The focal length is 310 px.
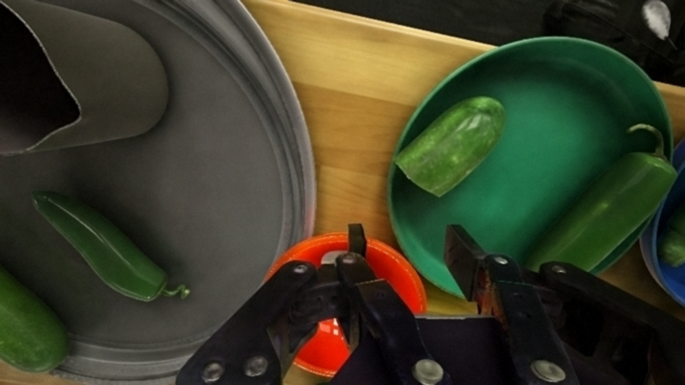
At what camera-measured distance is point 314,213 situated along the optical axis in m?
0.225

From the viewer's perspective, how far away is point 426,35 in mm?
202

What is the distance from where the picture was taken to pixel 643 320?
0.288 feet

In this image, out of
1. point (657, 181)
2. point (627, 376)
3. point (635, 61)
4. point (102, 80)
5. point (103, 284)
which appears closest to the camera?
point (627, 376)

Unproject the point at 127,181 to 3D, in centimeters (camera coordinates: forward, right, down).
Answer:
(23.1, -16.0, -0.8)

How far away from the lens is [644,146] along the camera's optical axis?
21.2 cm

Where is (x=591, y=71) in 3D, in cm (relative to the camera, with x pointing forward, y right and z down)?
(20.1, 16.1, -7.8)

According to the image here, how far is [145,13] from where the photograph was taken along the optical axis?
0.197m

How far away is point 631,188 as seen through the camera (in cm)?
19.4

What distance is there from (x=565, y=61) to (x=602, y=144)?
67mm

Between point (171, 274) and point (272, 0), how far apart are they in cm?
22.0

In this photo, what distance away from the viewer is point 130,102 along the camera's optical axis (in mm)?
174

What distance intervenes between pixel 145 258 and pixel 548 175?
1.010 ft

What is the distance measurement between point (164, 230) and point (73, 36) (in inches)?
5.68

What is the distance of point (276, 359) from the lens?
74mm

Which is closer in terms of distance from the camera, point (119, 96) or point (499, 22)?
point (119, 96)

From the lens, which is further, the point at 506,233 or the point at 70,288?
the point at 70,288
